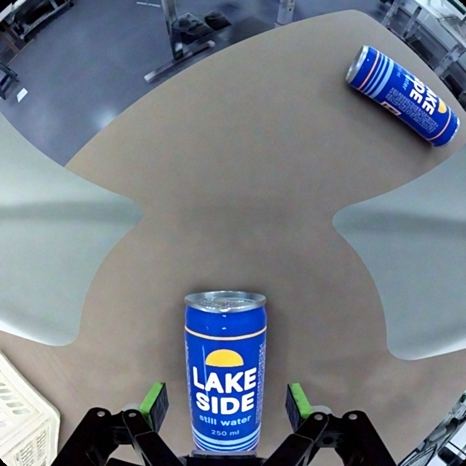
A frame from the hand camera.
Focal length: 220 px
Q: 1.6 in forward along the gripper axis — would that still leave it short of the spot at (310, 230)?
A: no
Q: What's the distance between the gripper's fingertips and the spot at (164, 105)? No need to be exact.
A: 10 in
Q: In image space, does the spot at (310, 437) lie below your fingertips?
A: yes
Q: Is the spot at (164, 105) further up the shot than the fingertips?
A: yes
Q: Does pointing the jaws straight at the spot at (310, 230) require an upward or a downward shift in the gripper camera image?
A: up
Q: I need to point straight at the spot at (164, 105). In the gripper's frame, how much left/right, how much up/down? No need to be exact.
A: 2 in to the left and 10 in up
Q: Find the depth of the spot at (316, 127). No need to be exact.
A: 7 in
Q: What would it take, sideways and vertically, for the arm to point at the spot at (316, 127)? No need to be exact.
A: 3 in to the right and 9 in up
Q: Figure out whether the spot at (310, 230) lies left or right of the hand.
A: right
